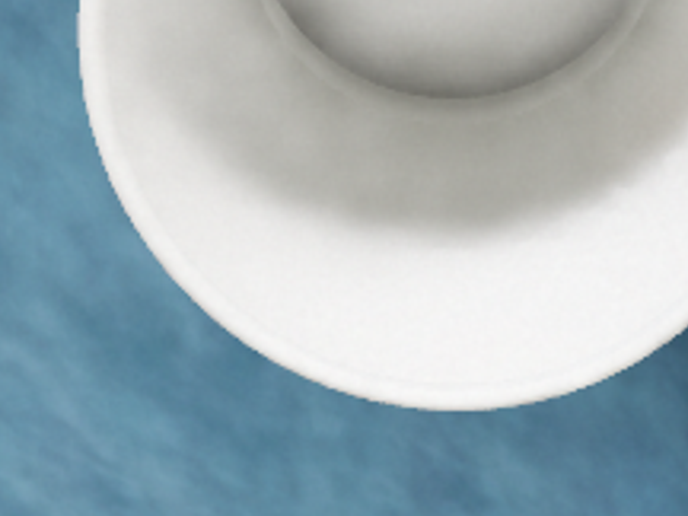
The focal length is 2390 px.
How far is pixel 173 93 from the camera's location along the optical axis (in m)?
0.257

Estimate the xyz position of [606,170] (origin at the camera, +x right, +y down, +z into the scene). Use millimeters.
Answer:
(30, -10, 275)

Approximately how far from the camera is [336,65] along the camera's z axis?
309mm

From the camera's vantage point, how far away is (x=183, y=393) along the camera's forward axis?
1.832ft

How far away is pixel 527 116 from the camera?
0.987 feet

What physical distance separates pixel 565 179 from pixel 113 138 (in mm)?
66

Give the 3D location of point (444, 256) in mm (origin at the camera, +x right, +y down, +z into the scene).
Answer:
(11, 0, 269)

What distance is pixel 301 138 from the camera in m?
0.284

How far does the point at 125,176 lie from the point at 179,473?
314mm

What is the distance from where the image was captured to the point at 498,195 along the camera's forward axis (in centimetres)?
28.2

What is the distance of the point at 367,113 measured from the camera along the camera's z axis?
0.301 metres

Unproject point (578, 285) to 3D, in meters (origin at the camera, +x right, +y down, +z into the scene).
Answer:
(0.025, 0.003, 0.255)

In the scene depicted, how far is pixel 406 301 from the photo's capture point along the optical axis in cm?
25.8

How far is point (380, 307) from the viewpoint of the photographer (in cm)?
25.6
